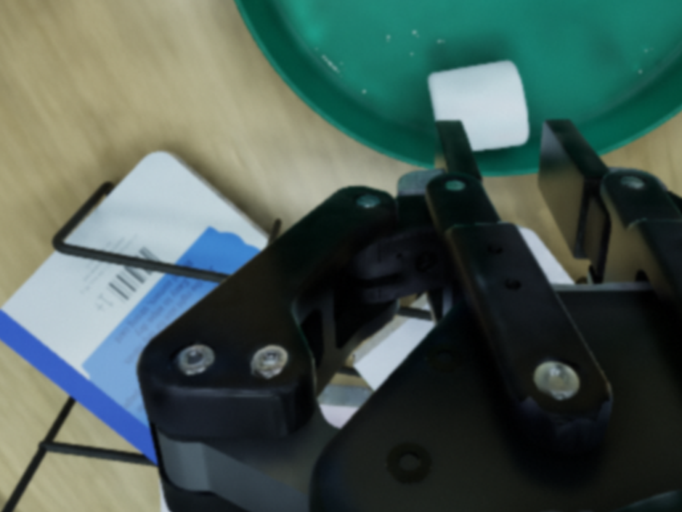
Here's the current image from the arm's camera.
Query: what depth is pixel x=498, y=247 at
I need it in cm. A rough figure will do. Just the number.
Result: 10
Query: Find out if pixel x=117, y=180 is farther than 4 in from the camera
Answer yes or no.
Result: yes
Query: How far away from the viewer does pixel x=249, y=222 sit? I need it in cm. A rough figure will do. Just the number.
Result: 24
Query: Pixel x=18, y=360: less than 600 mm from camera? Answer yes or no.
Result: yes
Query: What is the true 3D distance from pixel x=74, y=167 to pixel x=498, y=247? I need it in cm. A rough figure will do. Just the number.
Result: 20
